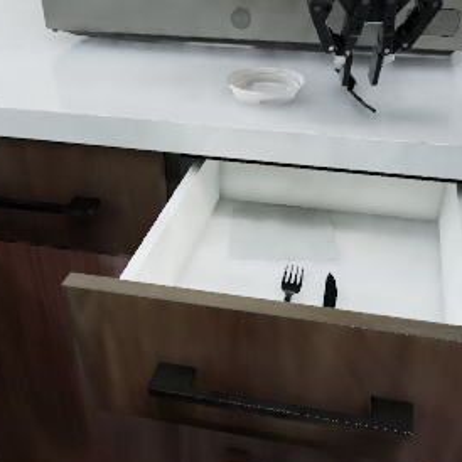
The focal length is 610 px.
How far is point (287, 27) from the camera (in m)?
0.843
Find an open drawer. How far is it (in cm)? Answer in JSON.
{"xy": [218, 333], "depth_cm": 50.9}
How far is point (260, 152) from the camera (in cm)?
68.5
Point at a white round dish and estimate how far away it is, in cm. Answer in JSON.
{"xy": [287, 81], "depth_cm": 76.7}
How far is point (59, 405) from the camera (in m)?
1.065
